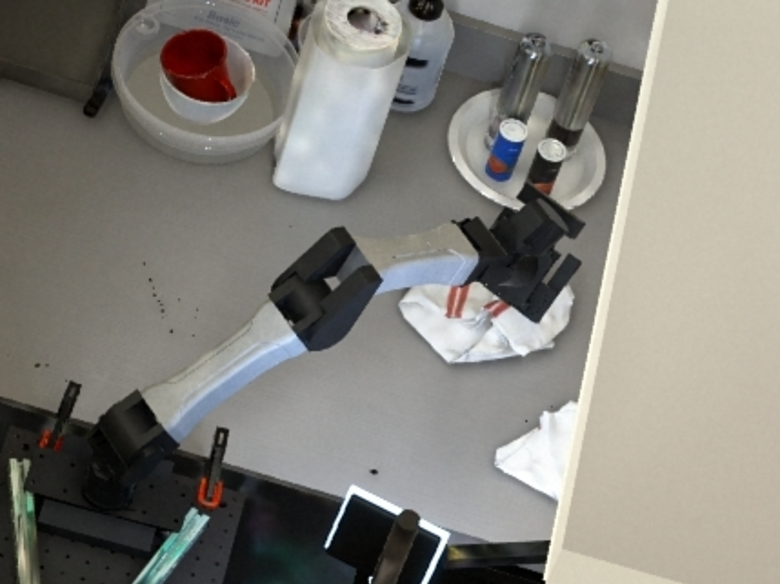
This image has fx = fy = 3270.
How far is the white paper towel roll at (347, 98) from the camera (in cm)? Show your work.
True span ≈ 13.6 cm
Edges: (291, 81), (388, 111)
Apparent span = sqrt((388 - 291)^2 + (111 - 81)^2) = 102 px
Depth = focal length * true span / apparent span = 3270 * 13.6 / 102 = 436.0 cm
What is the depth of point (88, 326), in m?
4.27
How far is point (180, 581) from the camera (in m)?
4.02
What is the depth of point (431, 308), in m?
4.41
